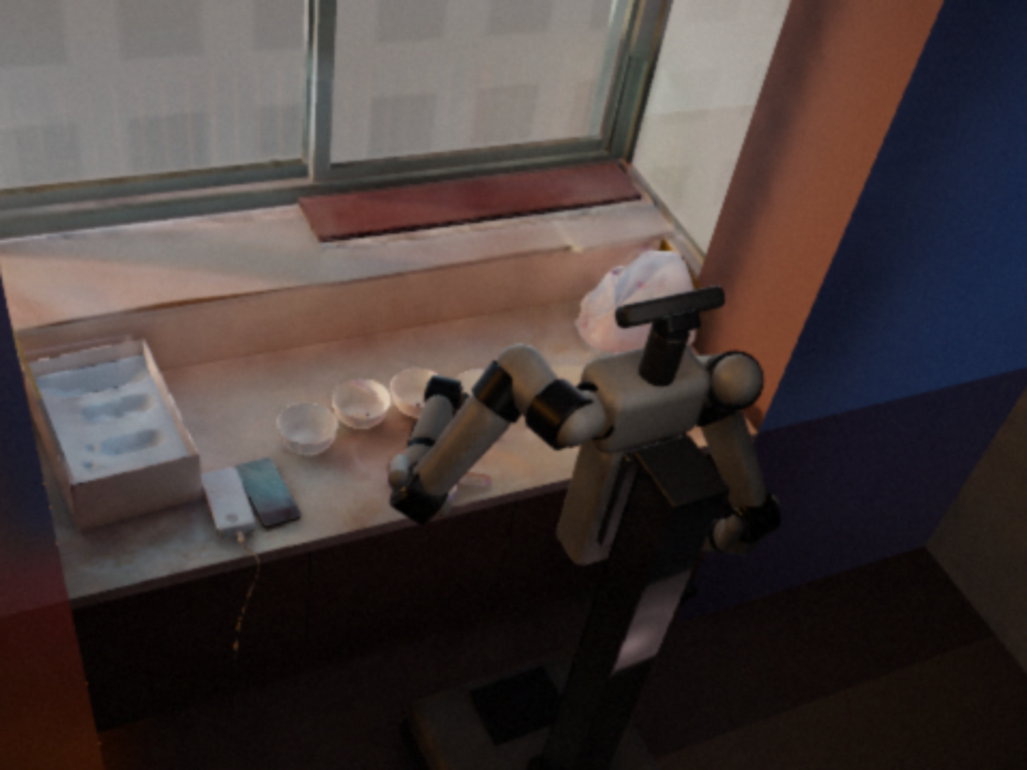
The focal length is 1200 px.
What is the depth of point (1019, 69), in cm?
216.8
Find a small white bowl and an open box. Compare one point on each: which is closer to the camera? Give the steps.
Small white bowl: pixel (352, 391), depth ≈ 250.5 cm
Open box: pixel (101, 494), depth ≈ 214.1 cm
Depths: 214.1 < 250.5
Answer: open box
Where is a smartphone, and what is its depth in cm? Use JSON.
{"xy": [277, 507], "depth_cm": 229.0}
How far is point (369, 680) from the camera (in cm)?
295.2
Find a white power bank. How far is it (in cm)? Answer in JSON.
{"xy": [236, 505], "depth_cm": 225.0}
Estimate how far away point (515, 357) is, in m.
1.852
